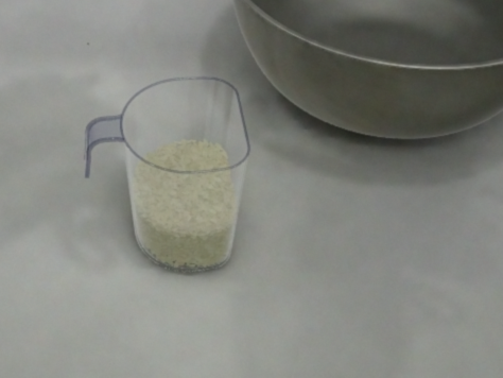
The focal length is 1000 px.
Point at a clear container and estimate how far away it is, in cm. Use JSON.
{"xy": [200, 224], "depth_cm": 49.2}
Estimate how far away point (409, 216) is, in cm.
55.2
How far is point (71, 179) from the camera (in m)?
0.570
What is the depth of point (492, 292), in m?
0.513
